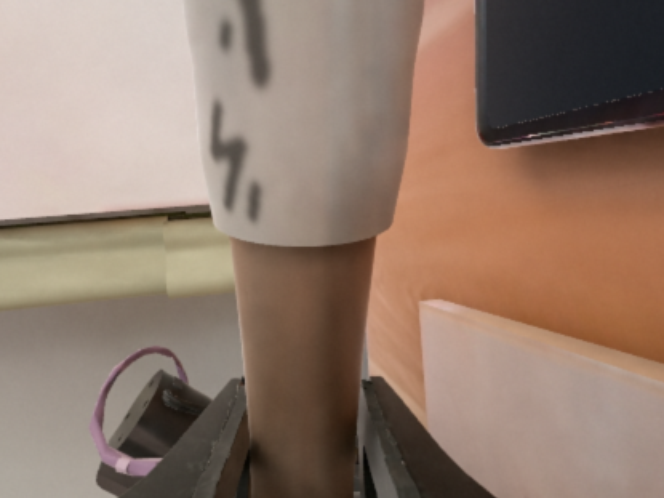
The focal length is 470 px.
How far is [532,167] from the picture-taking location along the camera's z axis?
0.581 feet

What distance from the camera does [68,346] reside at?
5.398 feet

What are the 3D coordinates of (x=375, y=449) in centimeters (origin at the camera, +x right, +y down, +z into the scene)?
(0.6, 3.1, 7.3)

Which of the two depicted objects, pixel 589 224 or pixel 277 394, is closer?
pixel 277 394

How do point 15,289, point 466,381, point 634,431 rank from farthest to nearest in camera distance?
point 15,289
point 466,381
point 634,431

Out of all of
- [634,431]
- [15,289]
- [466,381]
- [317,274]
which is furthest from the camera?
[15,289]

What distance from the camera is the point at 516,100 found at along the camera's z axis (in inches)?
6.15

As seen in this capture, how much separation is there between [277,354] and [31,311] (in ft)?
6.177

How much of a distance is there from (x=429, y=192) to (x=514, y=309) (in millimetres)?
86

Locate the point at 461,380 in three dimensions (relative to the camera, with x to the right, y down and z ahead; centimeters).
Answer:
(5.7, 5.9, 21.5)

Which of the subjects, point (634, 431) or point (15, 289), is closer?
point (634, 431)

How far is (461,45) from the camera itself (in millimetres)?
215

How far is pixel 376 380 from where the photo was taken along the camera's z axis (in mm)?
96

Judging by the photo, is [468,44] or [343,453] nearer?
[343,453]

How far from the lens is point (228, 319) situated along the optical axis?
1.783 meters

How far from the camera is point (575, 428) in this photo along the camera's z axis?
14.9 centimetres

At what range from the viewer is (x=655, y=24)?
0.110 metres

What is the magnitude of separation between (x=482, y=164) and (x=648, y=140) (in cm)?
7.8

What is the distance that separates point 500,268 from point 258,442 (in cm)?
15.2

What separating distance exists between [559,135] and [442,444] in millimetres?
166

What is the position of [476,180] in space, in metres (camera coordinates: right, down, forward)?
(0.062, -0.030, 0.213)

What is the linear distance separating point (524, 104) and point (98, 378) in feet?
6.191

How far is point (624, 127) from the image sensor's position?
120 millimetres
